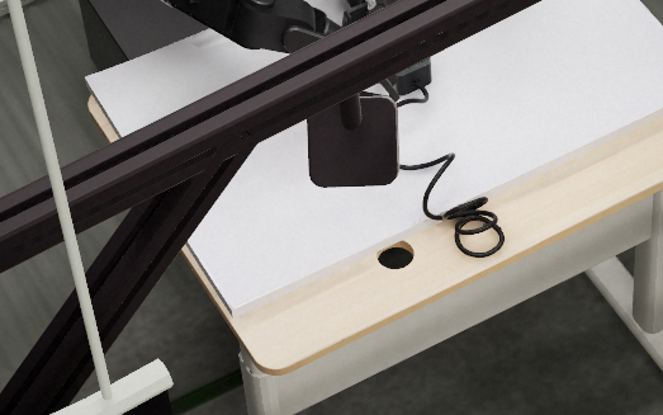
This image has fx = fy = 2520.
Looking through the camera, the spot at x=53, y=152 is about 1.65 m away.
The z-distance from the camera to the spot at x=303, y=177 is 3.65 m.
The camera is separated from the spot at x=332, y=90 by 2.03 m.
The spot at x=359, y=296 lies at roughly 3.53 m from the camera.
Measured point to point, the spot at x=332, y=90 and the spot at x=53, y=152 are 0.43 m apart.
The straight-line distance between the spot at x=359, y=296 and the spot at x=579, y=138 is 0.41 m.
